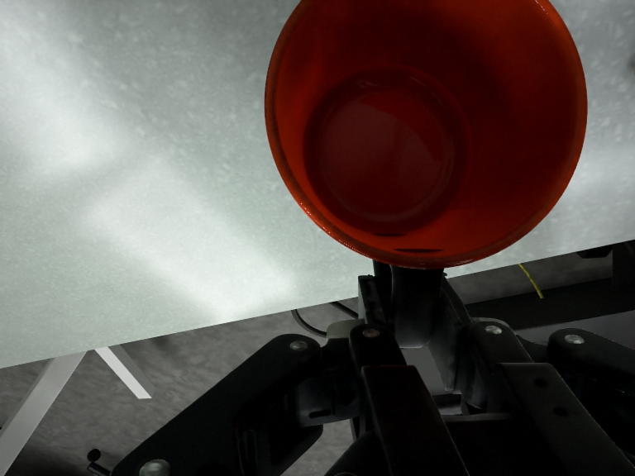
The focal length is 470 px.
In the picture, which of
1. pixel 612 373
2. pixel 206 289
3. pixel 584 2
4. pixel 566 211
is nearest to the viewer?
pixel 612 373

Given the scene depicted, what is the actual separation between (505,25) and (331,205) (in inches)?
3.71

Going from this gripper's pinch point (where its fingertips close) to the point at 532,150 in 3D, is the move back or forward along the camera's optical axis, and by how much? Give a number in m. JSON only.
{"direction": "back", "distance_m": 0.021}

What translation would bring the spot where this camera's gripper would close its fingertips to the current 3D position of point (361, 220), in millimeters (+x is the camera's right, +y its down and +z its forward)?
(-10, -31, 36)

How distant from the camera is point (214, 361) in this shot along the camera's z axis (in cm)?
171.4

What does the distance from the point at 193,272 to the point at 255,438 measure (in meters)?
0.248

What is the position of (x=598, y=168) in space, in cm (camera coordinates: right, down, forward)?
(15.3, -3.8, 25.5)

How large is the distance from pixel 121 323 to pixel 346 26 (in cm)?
31.4

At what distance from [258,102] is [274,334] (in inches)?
55.00

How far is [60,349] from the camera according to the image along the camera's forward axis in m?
0.412

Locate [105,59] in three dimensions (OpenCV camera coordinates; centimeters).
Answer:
(-10.7, -9.0, 23.6)

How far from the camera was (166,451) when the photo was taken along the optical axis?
83mm

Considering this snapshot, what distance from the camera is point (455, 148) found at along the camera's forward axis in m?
0.203

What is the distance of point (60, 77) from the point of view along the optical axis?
0.244 metres

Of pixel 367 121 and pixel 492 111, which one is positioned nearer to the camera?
pixel 492 111

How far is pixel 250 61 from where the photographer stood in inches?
9.09

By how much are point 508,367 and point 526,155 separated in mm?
79

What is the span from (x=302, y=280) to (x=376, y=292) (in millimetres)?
184

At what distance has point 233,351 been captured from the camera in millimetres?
1664

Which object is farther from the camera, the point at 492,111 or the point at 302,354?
the point at 492,111

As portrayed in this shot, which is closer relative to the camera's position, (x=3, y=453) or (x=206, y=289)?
(x=206, y=289)

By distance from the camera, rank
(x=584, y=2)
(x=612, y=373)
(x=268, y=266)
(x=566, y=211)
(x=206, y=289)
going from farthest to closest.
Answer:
1. (x=206, y=289)
2. (x=268, y=266)
3. (x=566, y=211)
4. (x=584, y=2)
5. (x=612, y=373)

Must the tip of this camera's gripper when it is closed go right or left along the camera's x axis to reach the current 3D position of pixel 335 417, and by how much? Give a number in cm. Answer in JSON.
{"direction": "left", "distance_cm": 2.5}

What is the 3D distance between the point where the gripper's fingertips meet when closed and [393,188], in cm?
5.9

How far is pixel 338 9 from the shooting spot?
0.141 meters

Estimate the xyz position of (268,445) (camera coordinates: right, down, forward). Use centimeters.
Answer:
(-1.1, 4.6, 10.2)

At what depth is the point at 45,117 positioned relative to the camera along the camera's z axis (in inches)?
10.26
